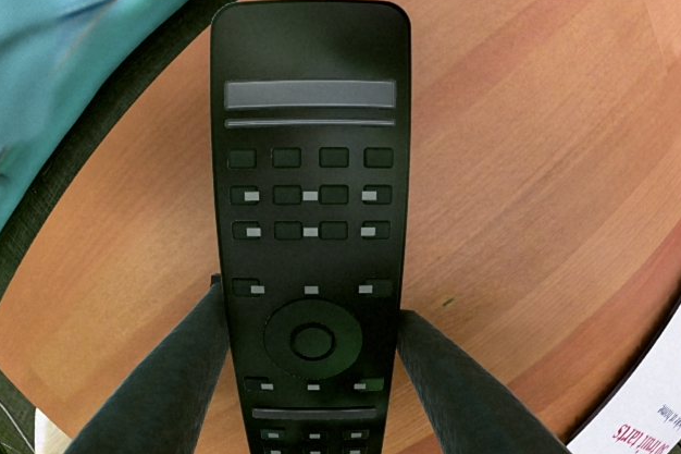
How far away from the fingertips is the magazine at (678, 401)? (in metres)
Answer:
0.32 meters
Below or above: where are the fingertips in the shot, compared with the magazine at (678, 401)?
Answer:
above
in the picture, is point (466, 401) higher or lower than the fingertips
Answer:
lower
